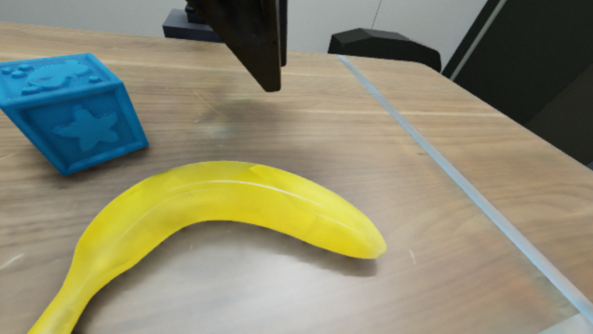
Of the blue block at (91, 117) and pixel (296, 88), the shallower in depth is the blue block at (91, 117).
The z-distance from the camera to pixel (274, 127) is 22 cm.
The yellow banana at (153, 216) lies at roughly 10 cm from the camera.
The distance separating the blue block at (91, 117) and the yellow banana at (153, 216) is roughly 9 cm.
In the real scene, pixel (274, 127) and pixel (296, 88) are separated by 10 cm, point to point.
